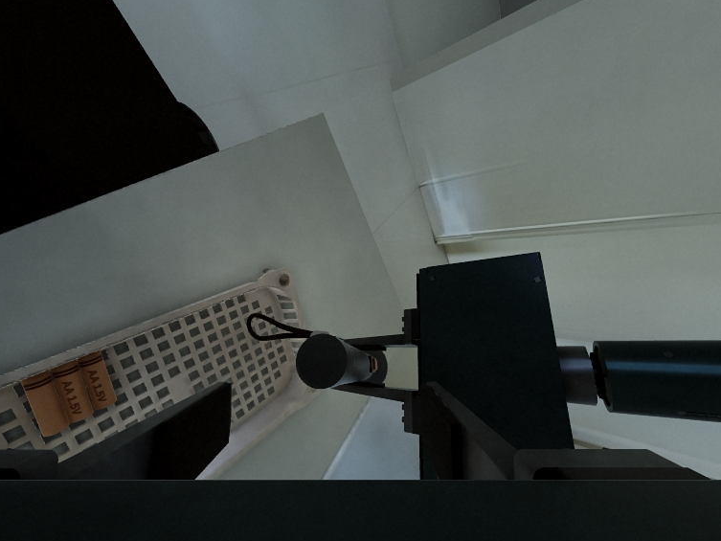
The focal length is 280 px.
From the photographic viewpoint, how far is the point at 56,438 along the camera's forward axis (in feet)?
0.710

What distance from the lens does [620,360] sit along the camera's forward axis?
15.3 cm

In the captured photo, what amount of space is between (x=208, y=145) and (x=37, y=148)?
0.860ft

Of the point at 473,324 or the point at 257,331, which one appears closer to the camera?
the point at 473,324

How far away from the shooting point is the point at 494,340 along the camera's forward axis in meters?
0.184

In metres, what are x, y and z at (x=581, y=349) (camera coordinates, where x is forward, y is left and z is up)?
(0.170, -0.133, -0.047)

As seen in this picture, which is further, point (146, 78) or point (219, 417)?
point (146, 78)

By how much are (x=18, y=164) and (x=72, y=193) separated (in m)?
0.046

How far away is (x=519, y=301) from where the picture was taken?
0.184 meters

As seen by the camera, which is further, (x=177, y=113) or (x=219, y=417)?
(x=177, y=113)

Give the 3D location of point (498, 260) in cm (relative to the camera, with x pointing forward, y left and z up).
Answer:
(19.8, -9.7, 0.6)

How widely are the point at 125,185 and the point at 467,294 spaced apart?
43.0cm

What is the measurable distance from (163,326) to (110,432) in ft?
0.301

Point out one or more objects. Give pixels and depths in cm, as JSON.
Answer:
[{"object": "white tray", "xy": [259, 424], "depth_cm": 32.5}, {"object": "black cylinder", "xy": [328, 362], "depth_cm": 14.5}, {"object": "orange battery", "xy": [52, 419], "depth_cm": 20.4}]

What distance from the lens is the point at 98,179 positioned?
34.4cm

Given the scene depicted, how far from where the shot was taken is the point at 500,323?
0.608 ft

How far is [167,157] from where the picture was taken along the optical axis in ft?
1.314

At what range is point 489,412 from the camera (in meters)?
0.173
